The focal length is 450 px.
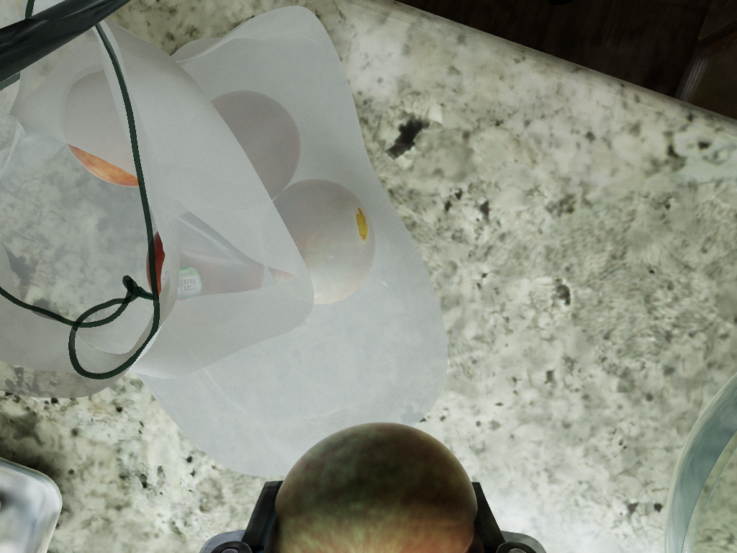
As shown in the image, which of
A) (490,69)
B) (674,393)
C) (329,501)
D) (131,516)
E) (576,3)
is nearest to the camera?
(329,501)

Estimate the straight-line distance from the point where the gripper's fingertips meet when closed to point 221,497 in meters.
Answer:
0.201

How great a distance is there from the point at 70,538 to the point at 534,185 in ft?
1.366

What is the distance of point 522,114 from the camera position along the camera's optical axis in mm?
286

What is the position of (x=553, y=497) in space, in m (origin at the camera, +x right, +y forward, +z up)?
(0.132, 0.317, -0.157)

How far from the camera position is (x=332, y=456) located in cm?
14.2

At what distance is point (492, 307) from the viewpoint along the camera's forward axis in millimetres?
302

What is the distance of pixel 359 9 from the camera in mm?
281

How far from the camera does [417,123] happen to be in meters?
0.289

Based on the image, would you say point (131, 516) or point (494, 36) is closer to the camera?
point (494, 36)

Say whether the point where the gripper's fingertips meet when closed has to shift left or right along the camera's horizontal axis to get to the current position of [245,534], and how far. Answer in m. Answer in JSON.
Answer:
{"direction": "left", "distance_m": 0.038}

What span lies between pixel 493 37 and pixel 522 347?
0.204 metres

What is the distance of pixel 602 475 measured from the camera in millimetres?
314

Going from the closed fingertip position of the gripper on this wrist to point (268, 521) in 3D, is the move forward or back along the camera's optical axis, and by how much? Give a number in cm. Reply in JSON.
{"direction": "back", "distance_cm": 3.1}

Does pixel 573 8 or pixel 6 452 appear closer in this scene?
pixel 6 452

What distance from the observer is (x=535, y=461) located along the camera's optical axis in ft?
1.030

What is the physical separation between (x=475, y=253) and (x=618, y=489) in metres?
0.197

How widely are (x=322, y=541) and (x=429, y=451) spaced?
4.1cm

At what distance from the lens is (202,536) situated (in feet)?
1.073

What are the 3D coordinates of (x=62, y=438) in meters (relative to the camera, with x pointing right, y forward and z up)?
(-0.220, 0.321, -0.116)

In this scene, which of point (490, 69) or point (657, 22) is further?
point (657, 22)

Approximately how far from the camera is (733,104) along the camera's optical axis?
83.7cm

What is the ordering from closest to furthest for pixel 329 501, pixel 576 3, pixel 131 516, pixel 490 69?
pixel 329 501 → pixel 490 69 → pixel 131 516 → pixel 576 3

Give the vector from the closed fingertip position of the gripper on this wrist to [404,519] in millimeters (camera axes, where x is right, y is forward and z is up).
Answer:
(9, -44, 16)

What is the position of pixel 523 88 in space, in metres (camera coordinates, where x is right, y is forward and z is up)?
(0.099, 0.285, 0.120)

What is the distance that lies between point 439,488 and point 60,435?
12.22 inches
